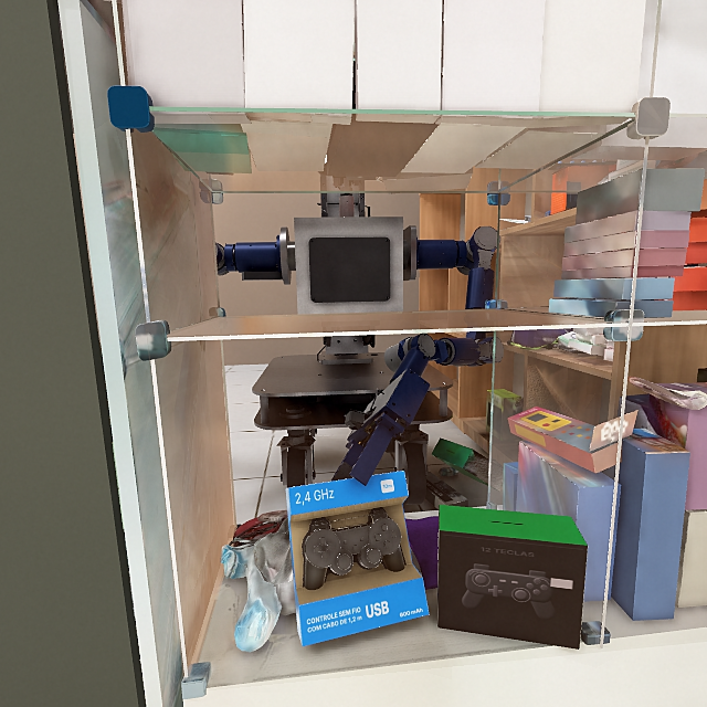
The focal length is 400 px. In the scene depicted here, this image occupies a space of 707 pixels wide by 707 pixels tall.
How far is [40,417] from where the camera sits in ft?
1.22

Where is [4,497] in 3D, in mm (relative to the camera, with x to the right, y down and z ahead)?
(-337, 139, 382)

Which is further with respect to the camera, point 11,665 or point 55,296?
point 11,665

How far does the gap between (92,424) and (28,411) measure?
58mm

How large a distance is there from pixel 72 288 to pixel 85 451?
15.4 centimetres

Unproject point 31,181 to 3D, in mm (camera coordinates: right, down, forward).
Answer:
(-277, -148, 340)

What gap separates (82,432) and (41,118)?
0.907 ft

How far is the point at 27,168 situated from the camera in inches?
13.30

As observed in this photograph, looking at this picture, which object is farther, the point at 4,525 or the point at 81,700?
the point at 81,700

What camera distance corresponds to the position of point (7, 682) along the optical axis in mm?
413

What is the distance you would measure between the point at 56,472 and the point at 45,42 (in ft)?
1.23

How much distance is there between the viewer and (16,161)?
1.103ft

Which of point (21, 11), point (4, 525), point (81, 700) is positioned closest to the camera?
point (21, 11)

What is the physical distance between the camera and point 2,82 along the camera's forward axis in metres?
0.33

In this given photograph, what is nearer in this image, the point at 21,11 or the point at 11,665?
the point at 21,11

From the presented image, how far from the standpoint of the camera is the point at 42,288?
354mm

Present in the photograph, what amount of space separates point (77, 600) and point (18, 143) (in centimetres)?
43.6

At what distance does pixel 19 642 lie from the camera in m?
0.41

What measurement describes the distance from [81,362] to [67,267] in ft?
0.28

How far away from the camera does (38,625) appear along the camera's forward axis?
405 mm

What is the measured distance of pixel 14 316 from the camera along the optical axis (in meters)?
0.36

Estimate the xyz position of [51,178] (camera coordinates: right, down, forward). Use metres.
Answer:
(-0.260, -0.151, 0.340)

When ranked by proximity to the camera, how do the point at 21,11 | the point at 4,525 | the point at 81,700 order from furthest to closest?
the point at 81,700, the point at 4,525, the point at 21,11
